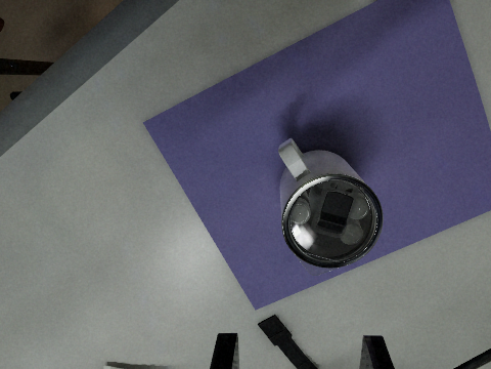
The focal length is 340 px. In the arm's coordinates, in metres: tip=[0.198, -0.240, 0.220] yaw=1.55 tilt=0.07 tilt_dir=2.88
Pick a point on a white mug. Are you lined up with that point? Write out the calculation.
White mug: pixel (319, 161)
Where the gripper would land: (281, 173)
Offset right in the image ≈ 0.034 m
Offset up in the image ≈ 0.027 m
Image right, in the arm's axes = (cos(yaw), sin(yaw)) = (cos(1.55), sin(1.55)) = (0.021, 1.000)
Image up, in the arm's axes = (-sin(yaw), cos(yaw)) = (-1.000, 0.021)
Move = offset right * image right + offset up * image up = 0.034 * (0.021, 1.000) + 0.027 * (-1.000, 0.021) = (-0.026, 0.035) m
Target = tip + move = (0.198, -0.240) + (-0.026, 0.035) = (0.172, -0.205) m
Distance to move = sqrt((-0.026)^2 + 0.035^2) = 0.044 m
Lined up (within 0.02 m)? 0.044 >= 0.02, so no
